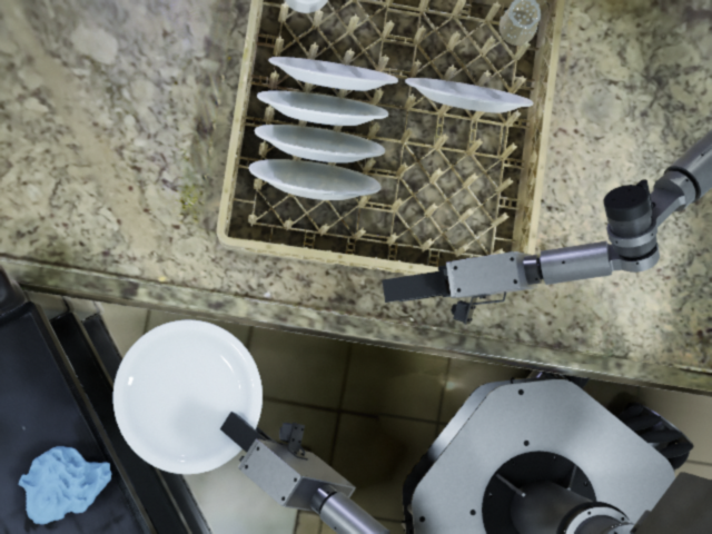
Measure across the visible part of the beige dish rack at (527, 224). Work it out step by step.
Actual size: about 49.8 cm
Edges: (234, 107), (547, 145)
Apparent size = sqrt((547 - 234)^2 + (145 - 107)^2) = 315 px
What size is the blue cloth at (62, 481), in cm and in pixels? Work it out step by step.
Actual size: about 12.9 cm
Edges: (25, 493), (110, 466)
Apparent size = sqrt((110 - 25)^2 + (493 - 466)^2) = 89 px
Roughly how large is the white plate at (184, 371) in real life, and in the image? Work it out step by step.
Actual size: about 20.4 cm
Edges: (188, 320), (188, 473)
Apparent size = 473 - 320 = 153 px
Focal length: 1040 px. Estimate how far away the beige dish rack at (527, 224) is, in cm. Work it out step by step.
Depth = focal length * actual size / apparent size = 1040 * 49.8 / 315 = 164.4 cm
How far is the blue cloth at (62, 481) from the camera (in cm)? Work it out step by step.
Depth = focal length * actual size / apparent size = 1040 * 12.9 / 89 = 150.7 cm
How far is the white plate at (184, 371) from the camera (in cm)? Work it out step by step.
Depth = focal length * actual size / apparent size = 1040 * 20.4 / 153 = 138.7 cm
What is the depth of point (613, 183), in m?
1.756
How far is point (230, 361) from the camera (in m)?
1.398
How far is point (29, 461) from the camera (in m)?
1.598
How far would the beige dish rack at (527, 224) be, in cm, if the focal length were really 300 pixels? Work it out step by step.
Depth = focal length * actual size / apparent size = 300 * 49.8 / 315 = 47.4 cm
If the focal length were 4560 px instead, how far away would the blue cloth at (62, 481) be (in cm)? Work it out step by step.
Depth = focal length * actual size / apparent size = 4560 * 12.9 / 89 = 660.9 cm
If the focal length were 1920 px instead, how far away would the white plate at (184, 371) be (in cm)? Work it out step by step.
Depth = focal length * actual size / apparent size = 1920 * 20.4 / 153 = 256.0 cm
